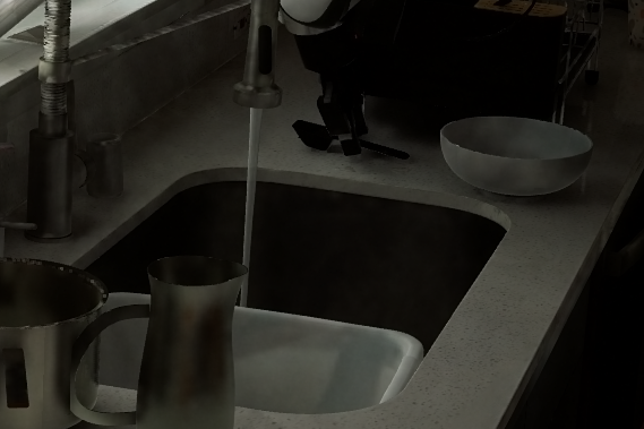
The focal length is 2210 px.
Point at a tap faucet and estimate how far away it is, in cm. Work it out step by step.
Location: (45, 147)
Edges: (53, 243), (62, 82)
Size in pixels = √((62 − 53)² + (243 − 82)²) = 161 px
Real size ≈ 17.5 cm
Distance from the camera = focal length × real size / size in pixels = 2210 × 17.5 / 161 = 240.2 cm
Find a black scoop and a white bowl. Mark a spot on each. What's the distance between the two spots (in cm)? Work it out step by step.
Black scoop: at (308, 133), depth ≈ 276.0 cm
White bowl: at (552, 146), depth ≈ 272.9 cm
Difference across the image ≈ 30.3 cm
Depth difference = 276.0 − 272.9 = 3.1 cm
Straight-line distance = √(difference across the image² + depth difference²) = √(30.3² + 3.1²) = 30.5 cm
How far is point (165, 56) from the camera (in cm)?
291.4
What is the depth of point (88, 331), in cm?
186.1
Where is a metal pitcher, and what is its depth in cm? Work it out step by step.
Location: (169, 391)
Edges: (75, 340), (232, 354)
Size in pixels = √((232 − 75)² + (354 − 340)²) = 158 px
Real size ≈ 13.7 cm
Distance from the camera = focal length × real size / size in pixels = 2210 × 13.7 / 158 = 191.6 cm
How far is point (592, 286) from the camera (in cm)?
269.8
